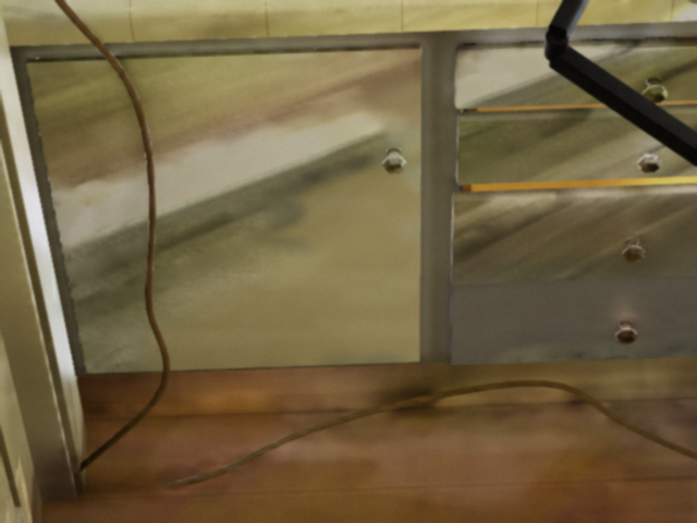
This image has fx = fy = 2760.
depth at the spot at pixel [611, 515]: 3.86 meters
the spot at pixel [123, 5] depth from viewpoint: 3.19 meters
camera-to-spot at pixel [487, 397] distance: 3.97 meters
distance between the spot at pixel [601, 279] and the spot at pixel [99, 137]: 0.73 meters
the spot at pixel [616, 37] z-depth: 3.27 meters
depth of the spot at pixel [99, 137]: 3.40 meters
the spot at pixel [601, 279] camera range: 3.69 meters
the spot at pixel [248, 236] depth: 3.60 meters
